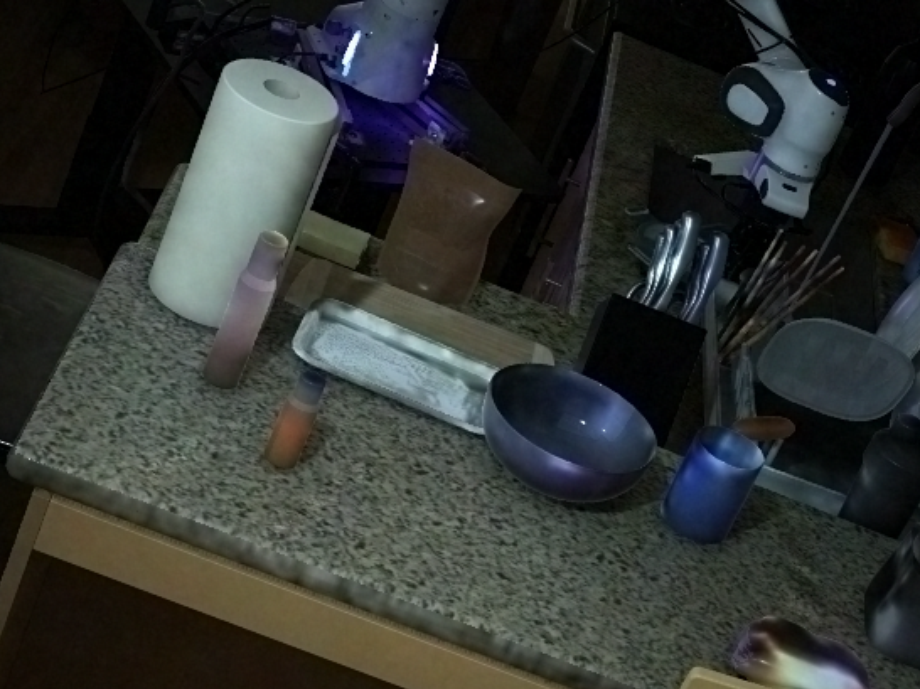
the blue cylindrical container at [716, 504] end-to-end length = 0.4 ft.
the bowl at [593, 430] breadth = 0.7 ft.
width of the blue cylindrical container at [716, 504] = 0.3 ft.
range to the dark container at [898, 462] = 10.3 ft.
